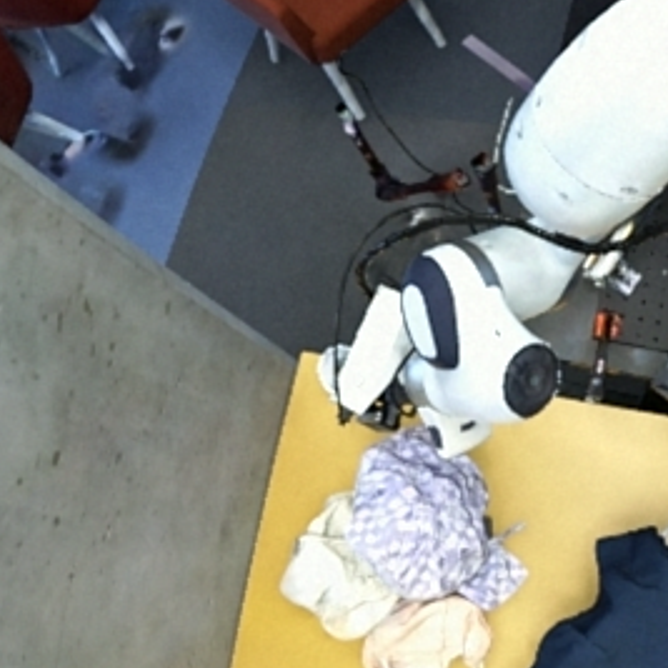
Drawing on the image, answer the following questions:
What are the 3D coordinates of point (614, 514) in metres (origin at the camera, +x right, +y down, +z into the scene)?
(0.398, 0.263, 0.959)

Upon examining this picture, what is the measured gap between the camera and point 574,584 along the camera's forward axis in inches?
37.40

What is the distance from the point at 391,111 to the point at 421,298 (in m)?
1.650

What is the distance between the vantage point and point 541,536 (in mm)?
985

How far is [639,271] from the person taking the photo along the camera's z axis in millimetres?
944

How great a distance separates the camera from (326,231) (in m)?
2.098

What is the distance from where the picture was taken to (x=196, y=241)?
7.353 feet

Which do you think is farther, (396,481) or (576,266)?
(396,481)

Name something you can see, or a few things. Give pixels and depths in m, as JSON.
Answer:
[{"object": "peach cloth", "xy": [404, 656], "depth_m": 0.975}]

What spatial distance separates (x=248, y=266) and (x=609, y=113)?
1824 millimetres

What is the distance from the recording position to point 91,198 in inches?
96.60

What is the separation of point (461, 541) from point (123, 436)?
0.461m

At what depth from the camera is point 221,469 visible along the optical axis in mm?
1002

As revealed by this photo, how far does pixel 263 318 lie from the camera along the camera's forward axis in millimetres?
2081

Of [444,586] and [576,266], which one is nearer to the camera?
[576,266]

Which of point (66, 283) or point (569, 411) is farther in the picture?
point (569, 411)

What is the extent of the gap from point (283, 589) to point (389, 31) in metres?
1.859

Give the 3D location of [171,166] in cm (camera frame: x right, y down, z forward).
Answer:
(-56.3, -55.9, 237.1)
